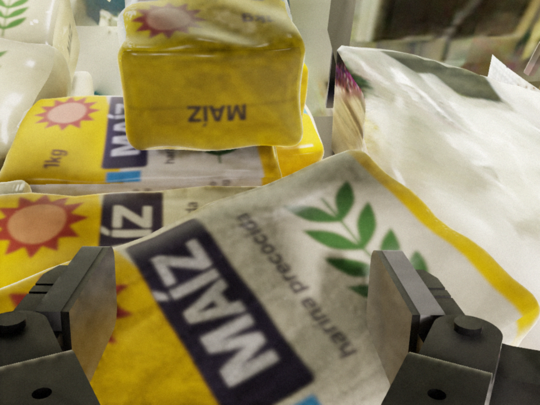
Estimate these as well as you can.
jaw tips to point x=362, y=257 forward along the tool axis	4.2 cm
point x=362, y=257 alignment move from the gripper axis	Right: 3.8 cm; down: 1.0 cm
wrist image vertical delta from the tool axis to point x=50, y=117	Up: 0.6 cm
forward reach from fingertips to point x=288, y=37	18.1 cm
